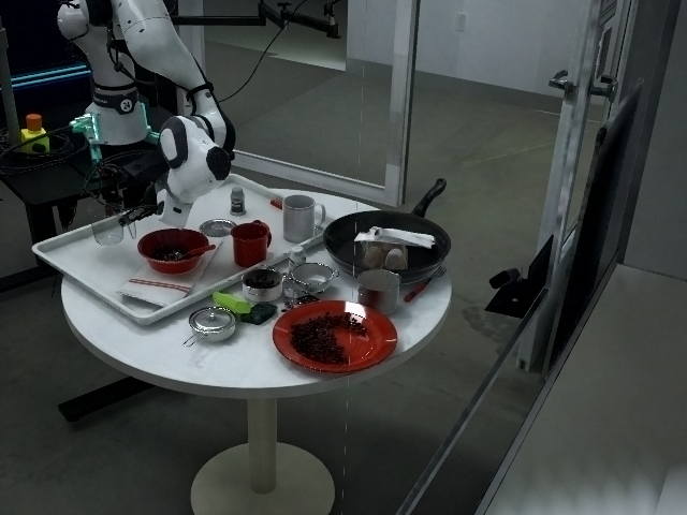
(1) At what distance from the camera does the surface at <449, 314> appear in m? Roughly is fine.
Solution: 3.2
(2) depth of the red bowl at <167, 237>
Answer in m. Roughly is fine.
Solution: 2.1
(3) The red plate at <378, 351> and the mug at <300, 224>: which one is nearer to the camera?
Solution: red plate
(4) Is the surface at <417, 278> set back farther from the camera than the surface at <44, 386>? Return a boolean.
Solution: false
